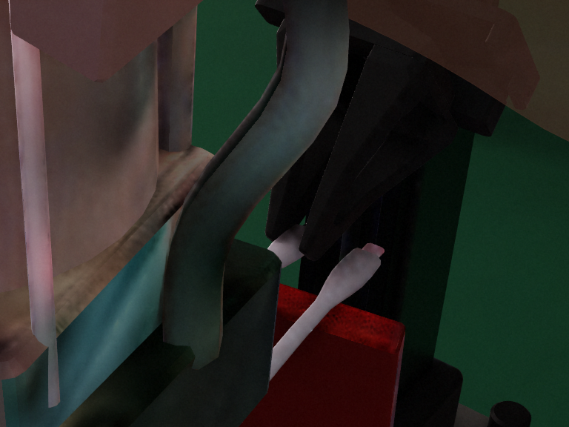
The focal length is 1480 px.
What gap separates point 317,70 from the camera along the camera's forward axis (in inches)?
9.61

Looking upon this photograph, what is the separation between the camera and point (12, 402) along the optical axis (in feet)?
0.824

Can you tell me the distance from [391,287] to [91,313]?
980 millimetres

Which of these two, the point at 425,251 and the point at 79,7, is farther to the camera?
the point at 425,251

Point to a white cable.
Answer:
(361, 264)

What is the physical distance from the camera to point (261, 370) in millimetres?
332

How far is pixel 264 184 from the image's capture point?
269mm

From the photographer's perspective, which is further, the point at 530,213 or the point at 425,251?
the point at 530,213

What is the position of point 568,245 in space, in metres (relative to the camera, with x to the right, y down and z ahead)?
(0.397, 0.045, 2.062)

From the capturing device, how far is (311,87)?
0.809 feet

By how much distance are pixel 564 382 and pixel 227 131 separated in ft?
2.253

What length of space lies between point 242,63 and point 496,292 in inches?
26.49

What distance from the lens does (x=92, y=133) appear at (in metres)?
0.258

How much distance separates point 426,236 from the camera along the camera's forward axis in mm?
1236

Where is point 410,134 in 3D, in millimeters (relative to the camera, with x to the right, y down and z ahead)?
(48, -30, 555)

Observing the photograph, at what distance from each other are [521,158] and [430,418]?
96.5 centimetres

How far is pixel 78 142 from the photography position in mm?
255
